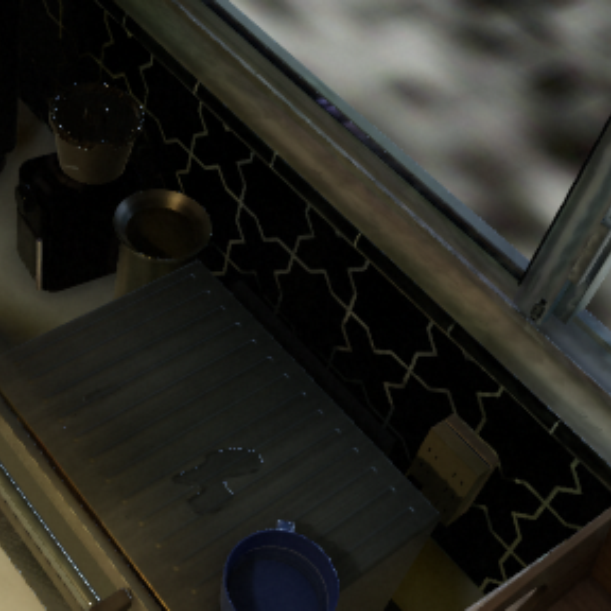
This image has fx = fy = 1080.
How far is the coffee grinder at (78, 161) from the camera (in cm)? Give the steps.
Real size ≈ 29.0 cm
Opposite edges: (75, 286), (81, 83)
Apparent size = √((81 − 75)² + (286 − 83)²) = 203 px
Depth = focal length × real size ÷ apparent size = 1080 × 29.0 ÷ 203 = 154.3 cm
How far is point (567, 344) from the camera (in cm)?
118.8
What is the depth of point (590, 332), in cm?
119.8
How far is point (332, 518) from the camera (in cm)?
109.0
